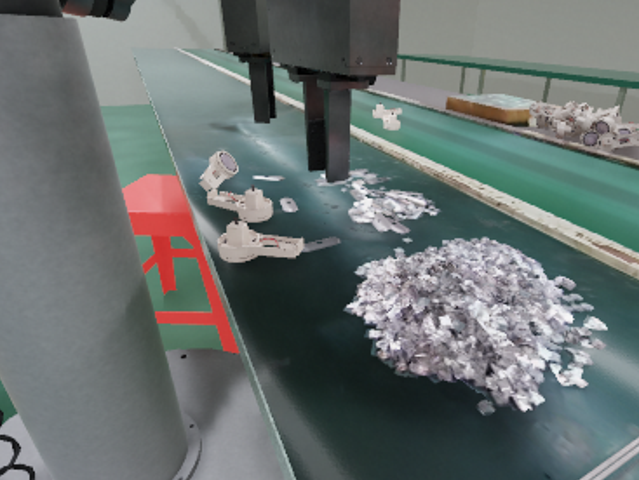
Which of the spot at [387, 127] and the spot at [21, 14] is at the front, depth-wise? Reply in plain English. Pretty sure it's the spot at [21, 14].
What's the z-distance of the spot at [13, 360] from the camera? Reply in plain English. Roughly 47.4 centimeters from the viewpoint.
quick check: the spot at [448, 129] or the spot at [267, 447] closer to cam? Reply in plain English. It looks like the spot at [267, 447] is nearer.
